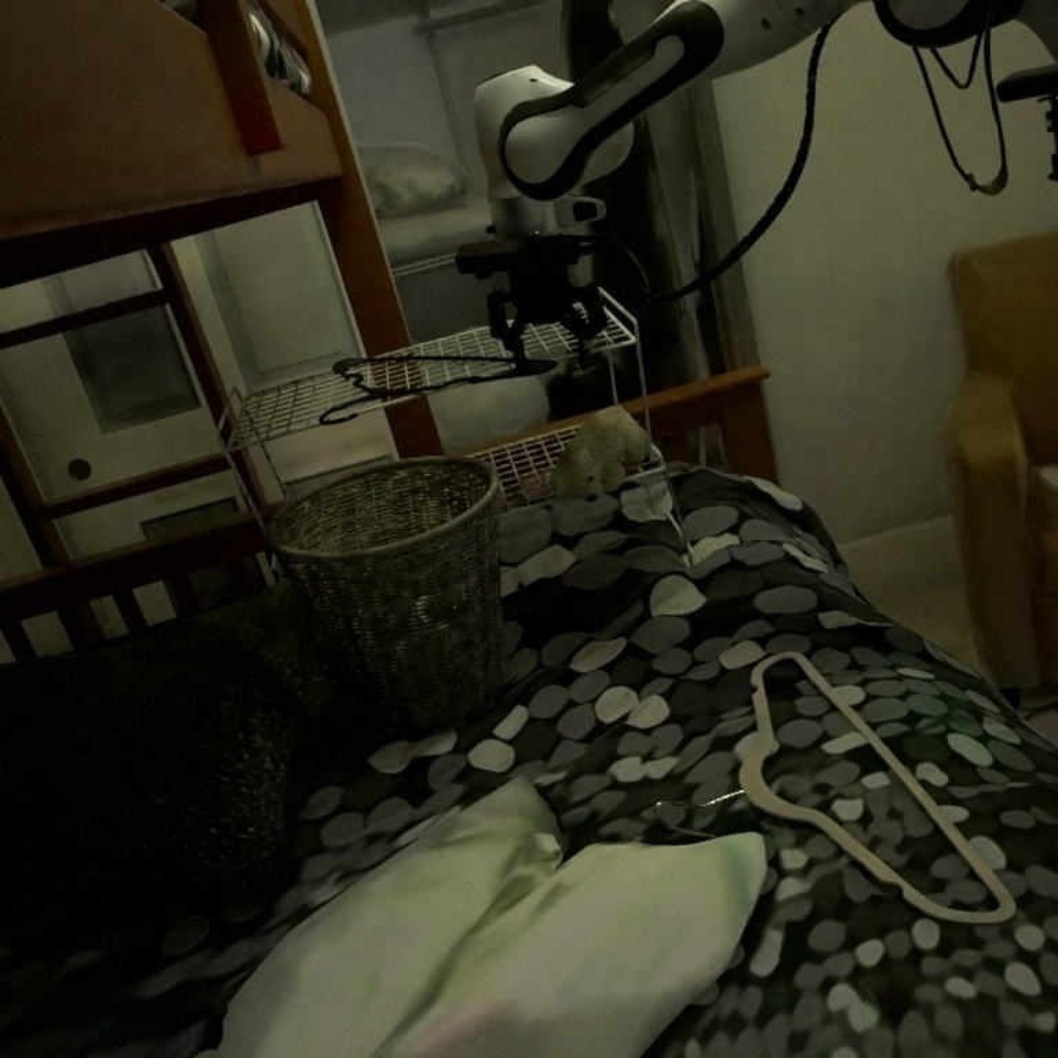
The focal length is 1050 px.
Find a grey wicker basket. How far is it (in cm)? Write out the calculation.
Location: (391, 710)
Endpoints: (381, 462), (388, 728)
Size in pixels = √((388 − 381)² + (728 − 462)²) = 266 px
Physical size ≈ 34.4 cm
Depth = focal length × physical size ÷ size in pixels = 1050 × 34.4 ÷ 266 = 135.8 cm
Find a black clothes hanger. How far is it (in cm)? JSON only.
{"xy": [543, 367], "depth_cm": 131.3}
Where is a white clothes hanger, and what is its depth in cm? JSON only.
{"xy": [853, 847], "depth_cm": 86.4}
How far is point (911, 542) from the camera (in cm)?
280.4
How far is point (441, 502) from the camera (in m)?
1.366
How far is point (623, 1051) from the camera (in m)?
0.740
